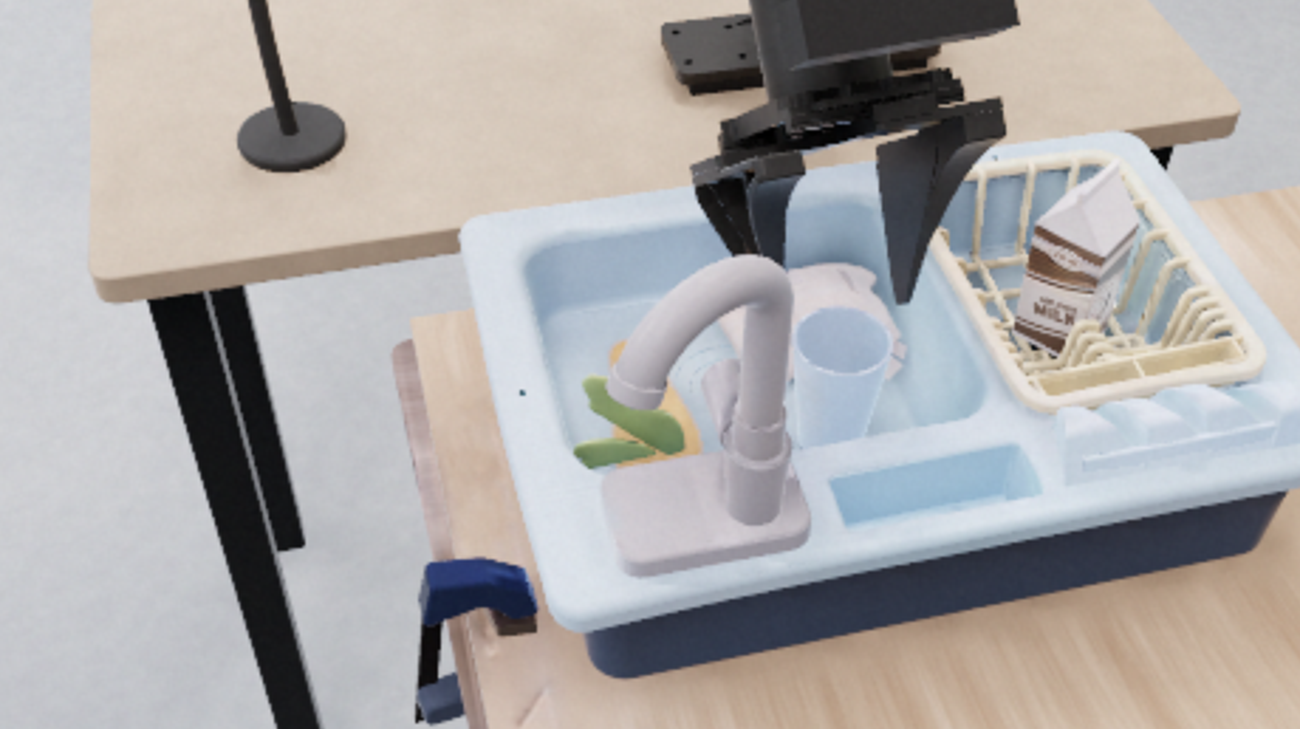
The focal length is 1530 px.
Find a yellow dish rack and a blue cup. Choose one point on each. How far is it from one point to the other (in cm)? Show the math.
Yellow dish rack: pixel (1095, 357), depth ≈ 77.1 cm
Blue cup: pixel (863, 346), depth ≈ 75.4 cm
Difference in the image plane ≈ 11.9 cm
Depth difference = 77.1 − 75.4 = 1.7 cm
Distance = √(difference in the image plane² + depth difference²) = √(11.9² + 1.7²) = 12.0 cm
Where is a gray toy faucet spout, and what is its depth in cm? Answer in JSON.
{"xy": [767, 323], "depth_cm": 57.4}
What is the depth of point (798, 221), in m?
0.841
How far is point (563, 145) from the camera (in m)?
1.046
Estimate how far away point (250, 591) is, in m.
1.222
